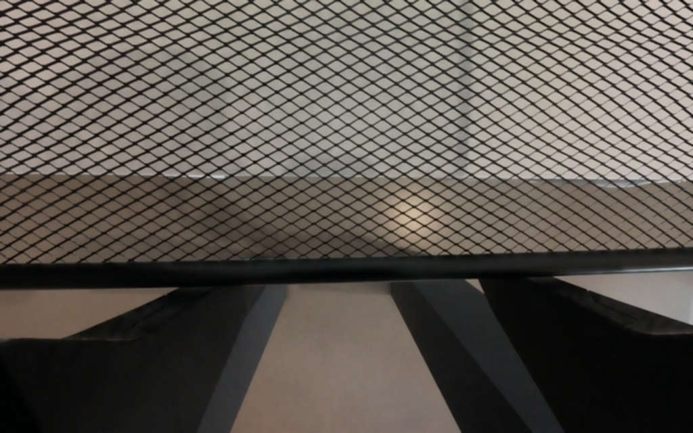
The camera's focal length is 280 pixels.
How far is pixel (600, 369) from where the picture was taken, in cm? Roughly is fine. 6 centimeters
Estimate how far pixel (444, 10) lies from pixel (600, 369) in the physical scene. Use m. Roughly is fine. 0.19 meters
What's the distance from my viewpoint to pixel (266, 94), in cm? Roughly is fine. 17 centimeters
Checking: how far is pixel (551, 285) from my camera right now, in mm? 78 millimeters
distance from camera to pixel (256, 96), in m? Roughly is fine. 0.17 meters
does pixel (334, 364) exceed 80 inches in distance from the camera no
